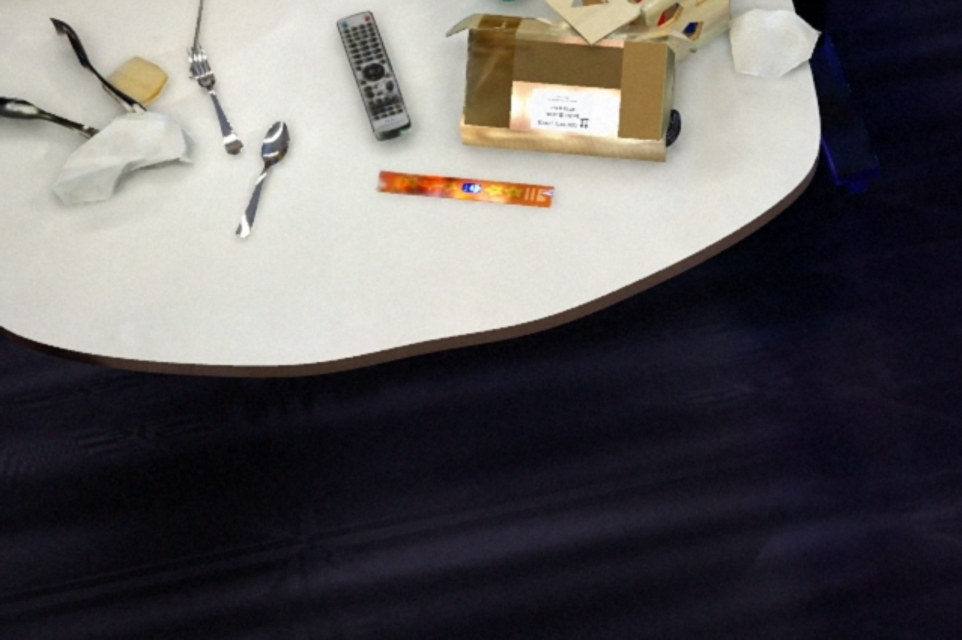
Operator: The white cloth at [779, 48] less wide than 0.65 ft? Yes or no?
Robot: Yes.
